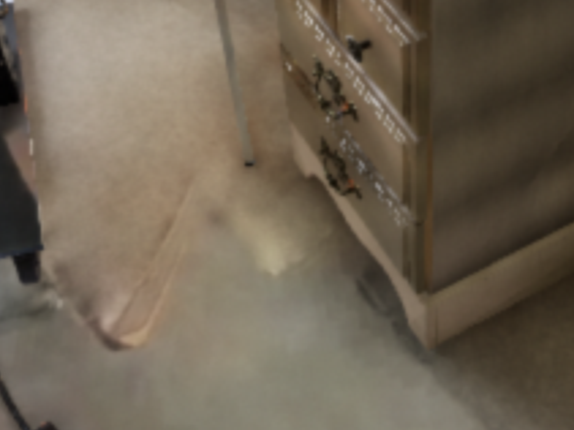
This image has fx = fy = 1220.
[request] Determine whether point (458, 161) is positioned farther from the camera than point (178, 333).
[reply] Nope.
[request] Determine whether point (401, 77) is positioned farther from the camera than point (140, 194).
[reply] Nope.
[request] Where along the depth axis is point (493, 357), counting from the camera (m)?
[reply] Looks like 1.63 metres.
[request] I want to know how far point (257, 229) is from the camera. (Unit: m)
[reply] Roughly 1.80 metres from the viewpoint.
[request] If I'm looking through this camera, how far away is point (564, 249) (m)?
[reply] 1.64 metres from the camera.
